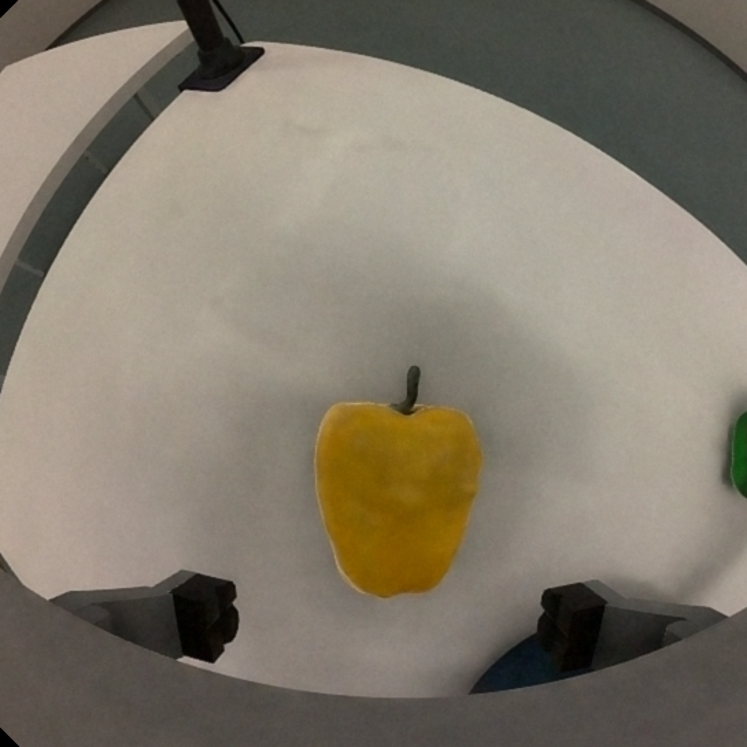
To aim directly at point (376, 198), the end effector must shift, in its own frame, up.
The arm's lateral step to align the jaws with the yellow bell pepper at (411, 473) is 0.8 centimeters to the right.
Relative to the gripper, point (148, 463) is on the left.
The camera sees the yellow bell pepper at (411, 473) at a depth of 12.5 centimeters.
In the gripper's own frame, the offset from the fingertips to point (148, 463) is 15.8 centimeters to the left, 2.0 centimeters up and 11.6 centimeters forward.
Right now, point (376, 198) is 22.6 centimeters from the gripper tips.
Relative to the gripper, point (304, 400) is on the left.
